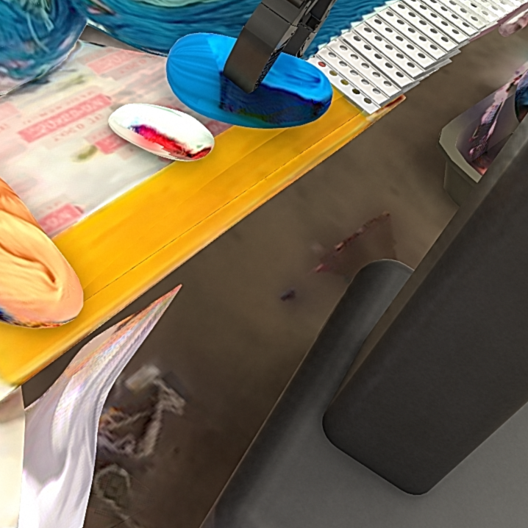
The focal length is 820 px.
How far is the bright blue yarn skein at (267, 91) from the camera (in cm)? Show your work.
True span: about 12.6 cm
Edge pixels: (167, 61), (327, 110)
Span in pixels = sqrt((327 - 167)^2 + (110 - 61)^2) = 167 px
Distance from the camera = focal length * true span / span in pixels = 820 * 12.6 / 167 = 61.9 cm
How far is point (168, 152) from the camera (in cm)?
58.5
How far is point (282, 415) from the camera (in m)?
0.923
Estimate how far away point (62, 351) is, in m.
0.483
